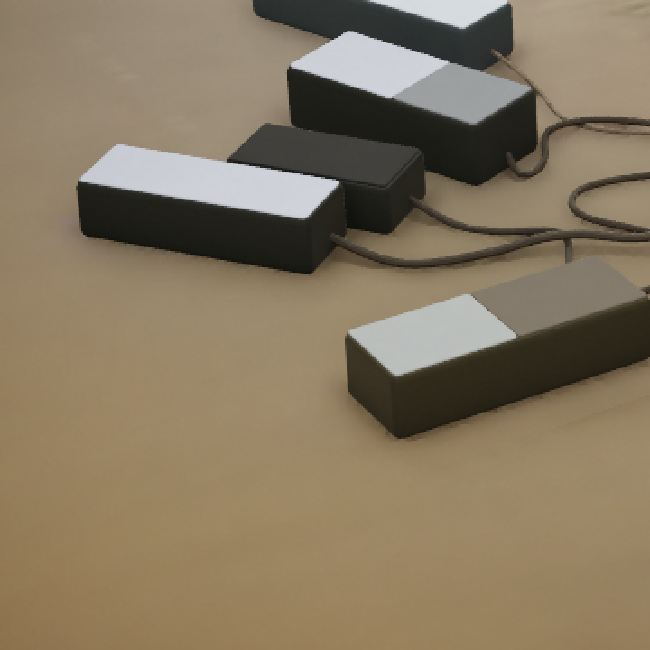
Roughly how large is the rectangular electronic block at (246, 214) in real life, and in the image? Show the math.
Real size ≈ 12.7 cm
Edges: (75, 186), (346, 231)
Apparent size = √((346 - 75)² + (231 - 186)²) = 275 px
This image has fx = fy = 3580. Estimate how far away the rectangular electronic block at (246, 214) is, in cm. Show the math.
Distance from the camera = focal length × real size / apparent size = 3580 × 12.7 / 275 = 165.3 cm
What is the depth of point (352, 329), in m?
1.521
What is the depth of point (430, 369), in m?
1.494
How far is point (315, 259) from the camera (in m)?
1.625
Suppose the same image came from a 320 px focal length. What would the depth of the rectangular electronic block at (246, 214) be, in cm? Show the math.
Distance from the camera = focal length × real size / apparent size = 320 × 12.7 / 275 = 14.8 cm
